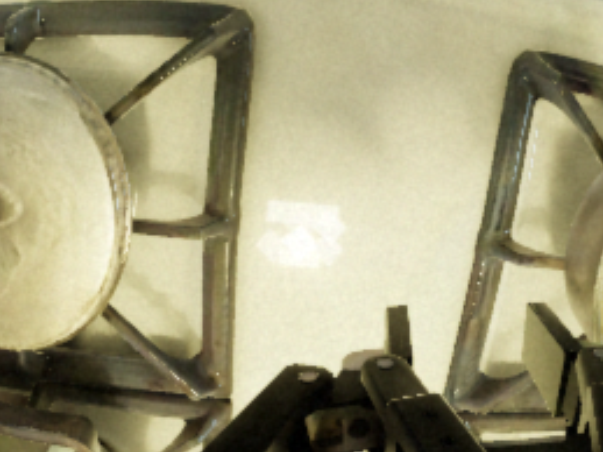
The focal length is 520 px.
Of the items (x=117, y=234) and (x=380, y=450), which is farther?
(x=117, y=234)

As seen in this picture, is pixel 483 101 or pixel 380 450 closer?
pixel 380 450

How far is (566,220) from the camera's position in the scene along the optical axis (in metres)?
0.319

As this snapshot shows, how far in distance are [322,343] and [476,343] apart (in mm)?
95

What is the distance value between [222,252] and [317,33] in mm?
129

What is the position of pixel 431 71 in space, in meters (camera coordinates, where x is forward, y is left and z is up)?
(0.271, -0.070, 0.086)

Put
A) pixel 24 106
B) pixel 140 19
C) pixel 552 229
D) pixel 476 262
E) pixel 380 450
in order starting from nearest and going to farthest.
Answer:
1. pixel 380 450
2. pixel 24 106
3. pixel 140 19
4. pixel 476 262
5. pixel 552 229

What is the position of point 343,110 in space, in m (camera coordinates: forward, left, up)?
(0.277, -0.022, 0.062)

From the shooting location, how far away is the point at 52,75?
226 mm

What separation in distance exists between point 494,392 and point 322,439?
21.8 centimetres

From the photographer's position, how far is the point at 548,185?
314mm

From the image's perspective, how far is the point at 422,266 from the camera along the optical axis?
29.9 centimetres

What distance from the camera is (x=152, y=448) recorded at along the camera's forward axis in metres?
0.362

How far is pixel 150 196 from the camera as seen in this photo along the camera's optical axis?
0.315 m

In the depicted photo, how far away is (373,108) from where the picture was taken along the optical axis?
0.276 metres

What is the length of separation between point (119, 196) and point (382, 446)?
0.174m

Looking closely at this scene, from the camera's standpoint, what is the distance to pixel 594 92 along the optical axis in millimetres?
268

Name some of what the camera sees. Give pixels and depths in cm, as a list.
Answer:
- burner grate [215,29]: 23.8 cm
- silver pot lid [1,187]: 23.1 cm
